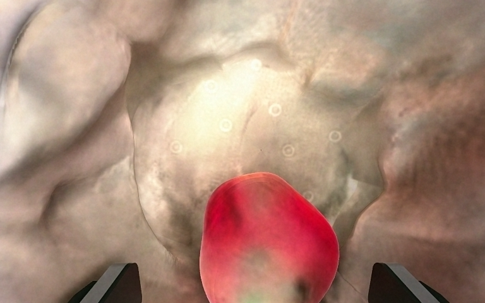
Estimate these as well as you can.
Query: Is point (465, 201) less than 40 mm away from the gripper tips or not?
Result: nope
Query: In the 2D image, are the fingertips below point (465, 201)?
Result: yep
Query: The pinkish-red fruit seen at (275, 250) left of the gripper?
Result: nope
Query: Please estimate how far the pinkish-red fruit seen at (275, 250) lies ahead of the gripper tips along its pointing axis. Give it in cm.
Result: 1.3 cm
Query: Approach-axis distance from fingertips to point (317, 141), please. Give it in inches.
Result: 3.0 in
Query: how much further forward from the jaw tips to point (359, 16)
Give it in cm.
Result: 4.3 cm
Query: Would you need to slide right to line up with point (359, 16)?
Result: yep
